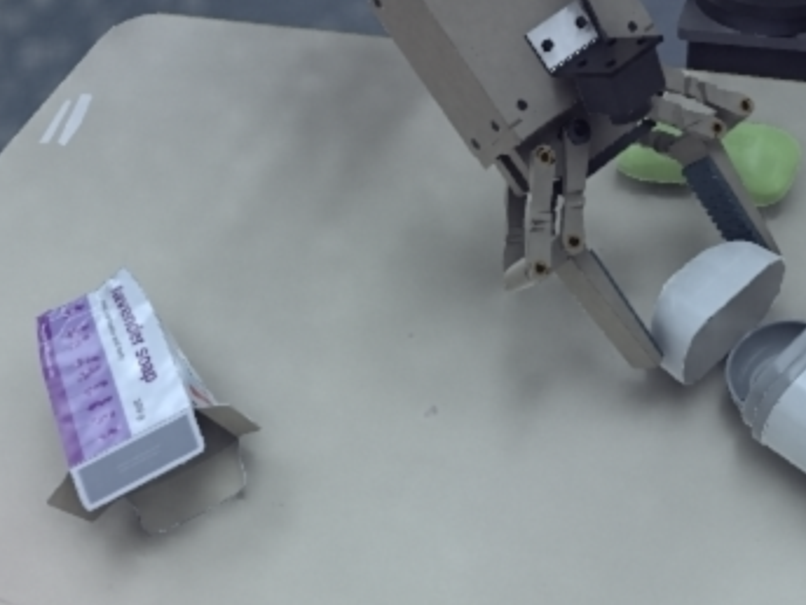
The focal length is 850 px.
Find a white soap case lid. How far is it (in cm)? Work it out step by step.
Pixel: (685, 327)
Edge pixels: (660, 351), (768, 251)
Size in pixels = √((768 - 660)² + (351 - 251)²) = 147 px
Real size ≈ 6.2 cm
Distance = focal length · real size / size in pixels = 850 · 6.2 / 147 = 35.9 cm
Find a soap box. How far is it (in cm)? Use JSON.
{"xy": [125, 378], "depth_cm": 37.3}
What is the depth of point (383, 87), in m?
0.524
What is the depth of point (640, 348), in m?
0.349
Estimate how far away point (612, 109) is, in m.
0.311
